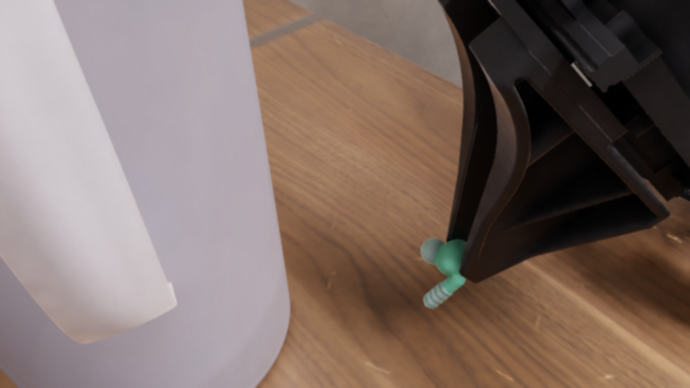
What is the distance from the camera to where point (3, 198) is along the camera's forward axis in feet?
0.370

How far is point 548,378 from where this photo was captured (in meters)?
0.276

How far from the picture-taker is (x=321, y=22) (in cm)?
60.0

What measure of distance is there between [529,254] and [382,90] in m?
0.274

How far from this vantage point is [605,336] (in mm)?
290

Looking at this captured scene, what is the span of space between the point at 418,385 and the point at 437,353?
2.0 cm

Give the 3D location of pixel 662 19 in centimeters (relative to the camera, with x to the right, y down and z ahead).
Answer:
(8.7, -4.8, 16.3)

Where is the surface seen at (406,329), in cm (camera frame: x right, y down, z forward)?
(3.1, 6.9, 30.5)

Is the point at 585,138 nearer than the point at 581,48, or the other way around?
the point at 581,48

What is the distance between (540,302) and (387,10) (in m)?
0.715

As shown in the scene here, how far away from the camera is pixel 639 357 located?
28.0cm

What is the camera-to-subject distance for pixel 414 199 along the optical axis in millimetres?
381

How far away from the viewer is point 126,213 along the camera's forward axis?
0.129 meters

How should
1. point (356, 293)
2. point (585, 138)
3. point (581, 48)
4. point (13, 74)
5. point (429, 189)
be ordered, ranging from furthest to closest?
point (429, 189) > point (356, 293) > point (585, 138) > point (581, 48) > point (13, 74)

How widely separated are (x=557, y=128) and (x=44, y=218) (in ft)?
0.456

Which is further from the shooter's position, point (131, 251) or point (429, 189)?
point (429, 189)

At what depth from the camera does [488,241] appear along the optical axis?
232 millimetres
